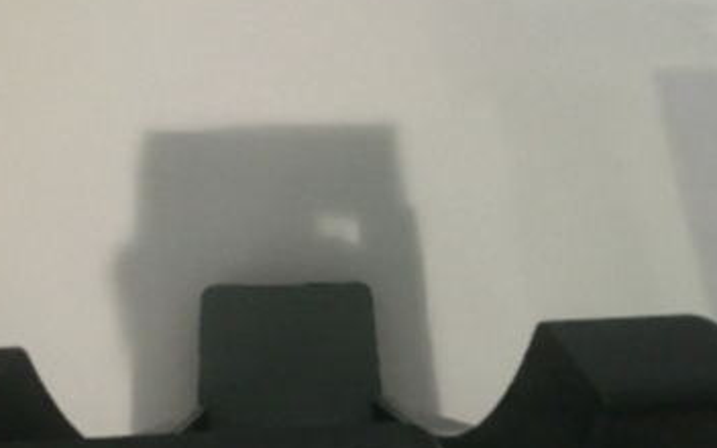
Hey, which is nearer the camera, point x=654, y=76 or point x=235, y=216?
point x=235, y=216
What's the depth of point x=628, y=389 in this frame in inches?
1.9 inches
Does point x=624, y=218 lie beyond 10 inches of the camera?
nope
